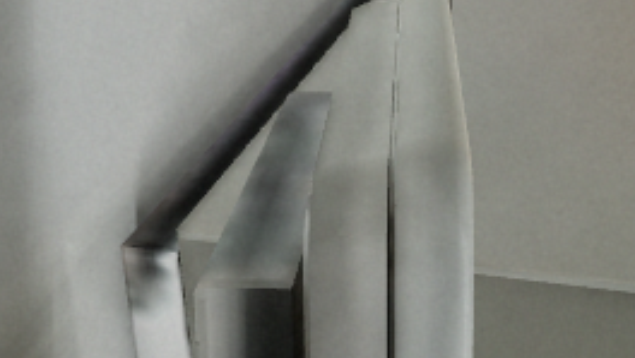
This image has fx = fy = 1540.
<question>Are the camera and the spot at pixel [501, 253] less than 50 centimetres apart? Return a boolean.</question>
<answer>True</answer>
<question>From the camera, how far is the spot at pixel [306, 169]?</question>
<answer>17.2 centimetres.</answer>
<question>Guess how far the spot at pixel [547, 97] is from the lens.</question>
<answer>40.6 centimetres.</answer>
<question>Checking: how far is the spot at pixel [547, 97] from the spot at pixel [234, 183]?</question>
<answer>9.0 centimetres.</answer>
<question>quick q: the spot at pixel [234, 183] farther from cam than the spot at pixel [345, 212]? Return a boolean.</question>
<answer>True</answer>
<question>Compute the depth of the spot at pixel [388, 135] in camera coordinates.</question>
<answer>13.7 centimetres.</answer>
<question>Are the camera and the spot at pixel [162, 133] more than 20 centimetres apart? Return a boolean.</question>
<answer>True</answer>
